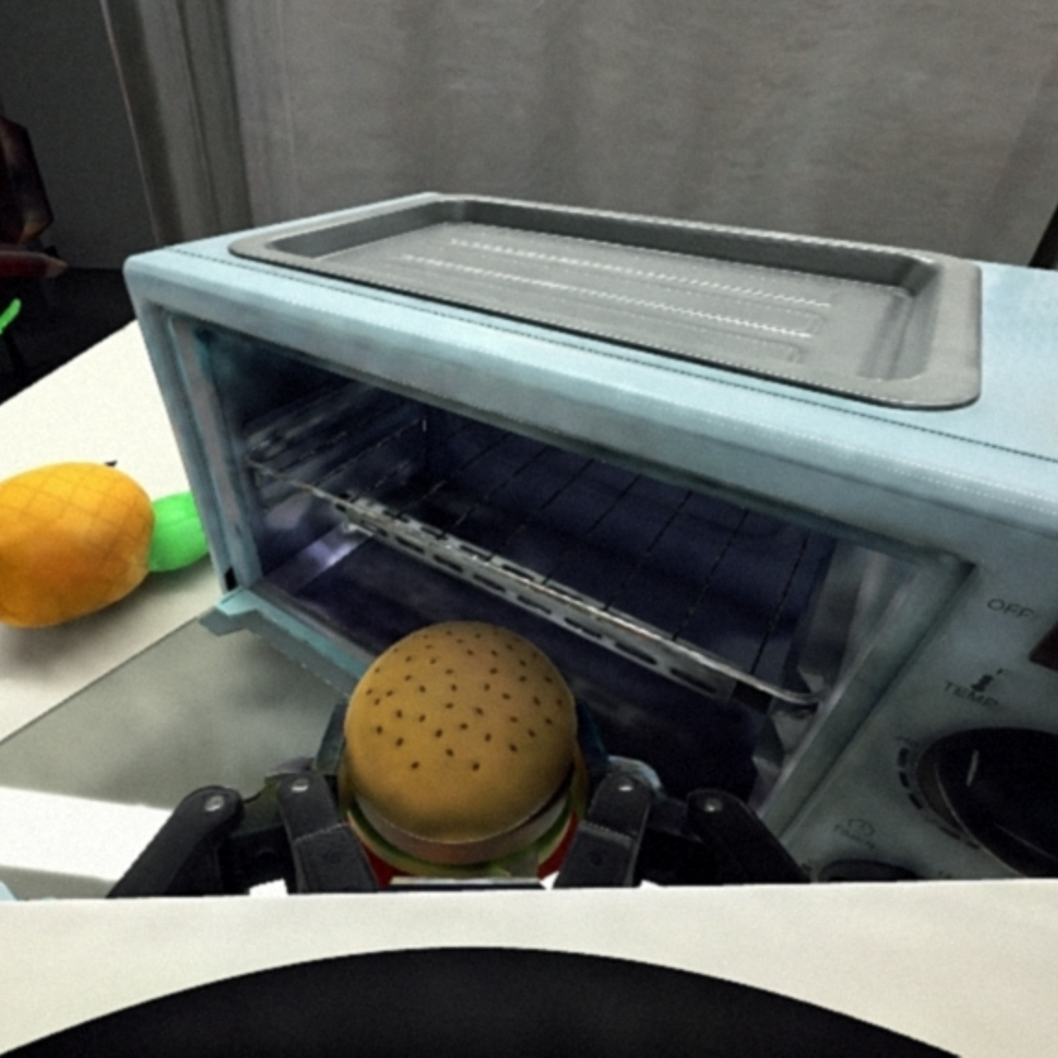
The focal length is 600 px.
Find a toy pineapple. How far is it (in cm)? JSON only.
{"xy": [26, 572], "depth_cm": 29.2}
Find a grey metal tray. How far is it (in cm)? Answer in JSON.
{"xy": [655, 278], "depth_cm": 22.2}
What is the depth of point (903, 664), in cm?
12.5
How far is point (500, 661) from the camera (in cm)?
16.8
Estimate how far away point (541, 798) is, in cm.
15.1
